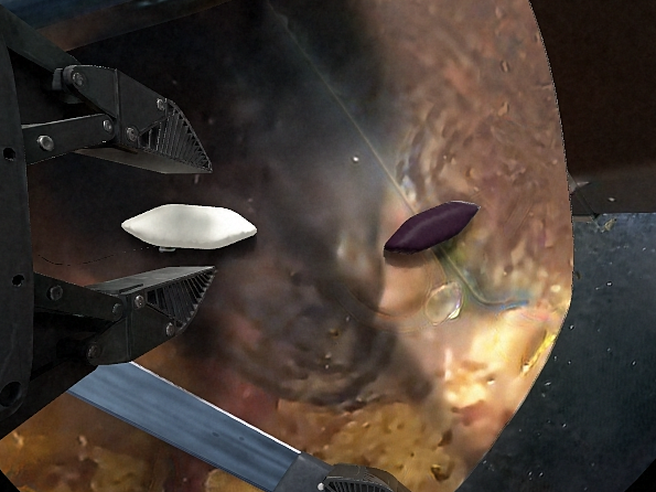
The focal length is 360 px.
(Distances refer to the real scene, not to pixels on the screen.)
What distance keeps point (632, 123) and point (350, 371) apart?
0.364 metres

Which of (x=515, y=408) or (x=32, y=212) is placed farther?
(x=515, y=408)

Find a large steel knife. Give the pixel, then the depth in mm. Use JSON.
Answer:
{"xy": [286, 468], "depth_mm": 240}

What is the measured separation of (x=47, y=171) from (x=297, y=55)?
164mm

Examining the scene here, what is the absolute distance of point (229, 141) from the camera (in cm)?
22.8

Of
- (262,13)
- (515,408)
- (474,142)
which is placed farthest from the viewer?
(515,408)

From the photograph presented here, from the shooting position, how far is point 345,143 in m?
0.245

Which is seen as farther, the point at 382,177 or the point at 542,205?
the point at 542,205

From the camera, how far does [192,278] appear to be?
0.552ft

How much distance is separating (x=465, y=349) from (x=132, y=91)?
0.868ft

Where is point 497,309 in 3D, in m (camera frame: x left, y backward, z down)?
(-0.131, -0.281, 0.049)

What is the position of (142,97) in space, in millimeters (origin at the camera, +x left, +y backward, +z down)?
(67, -131, -54)

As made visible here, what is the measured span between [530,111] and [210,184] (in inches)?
9.57

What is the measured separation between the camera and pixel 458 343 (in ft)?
0.900

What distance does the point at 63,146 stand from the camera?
9.5cm

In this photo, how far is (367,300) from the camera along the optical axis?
0.837ft

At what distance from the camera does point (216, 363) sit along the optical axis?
23.3 cm

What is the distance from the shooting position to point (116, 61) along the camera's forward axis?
21.0 cm
